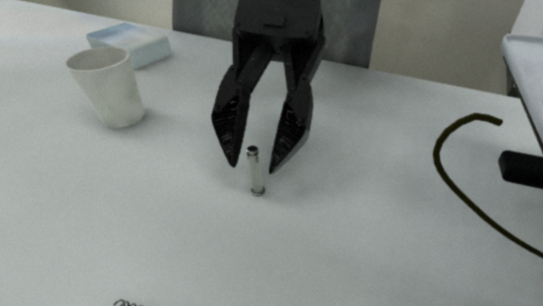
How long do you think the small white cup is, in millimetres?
I make the small white cup about 98 mm.
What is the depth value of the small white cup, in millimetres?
Maybe 355 mm.
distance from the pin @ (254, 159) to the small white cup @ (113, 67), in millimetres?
I'd say 212 mm.
